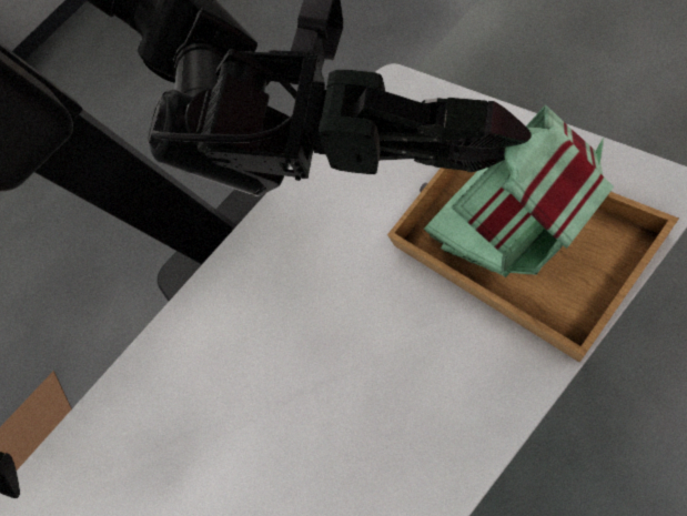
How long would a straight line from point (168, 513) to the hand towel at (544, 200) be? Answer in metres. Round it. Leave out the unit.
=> 0.65
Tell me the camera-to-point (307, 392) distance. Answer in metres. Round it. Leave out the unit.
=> 0.57
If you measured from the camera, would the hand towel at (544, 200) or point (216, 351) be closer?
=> hand towel at (544, 200)
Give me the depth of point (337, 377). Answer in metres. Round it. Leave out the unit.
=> 0.56
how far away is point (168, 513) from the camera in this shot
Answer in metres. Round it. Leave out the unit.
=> 0.58
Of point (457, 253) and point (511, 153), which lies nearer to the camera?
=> point (511, 153)
